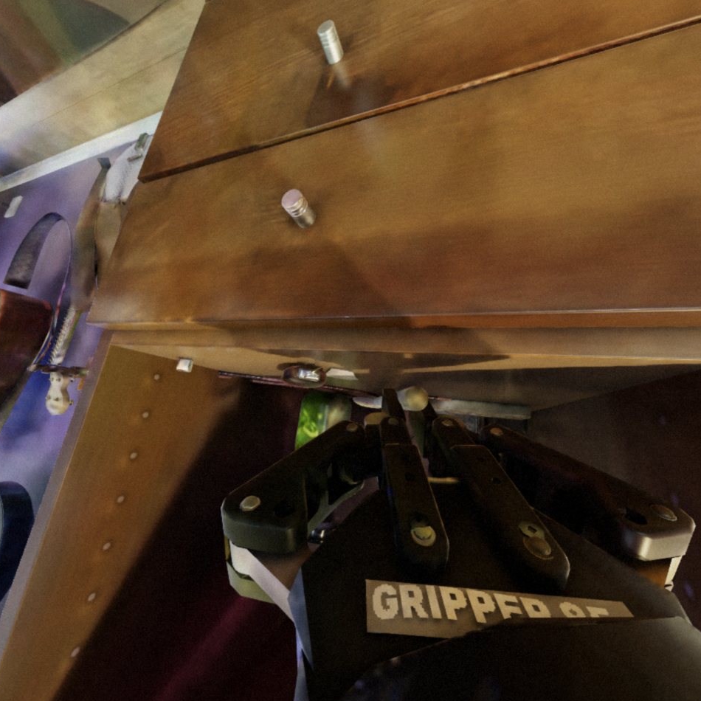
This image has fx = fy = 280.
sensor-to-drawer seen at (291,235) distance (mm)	156
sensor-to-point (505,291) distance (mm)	107
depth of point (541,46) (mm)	127
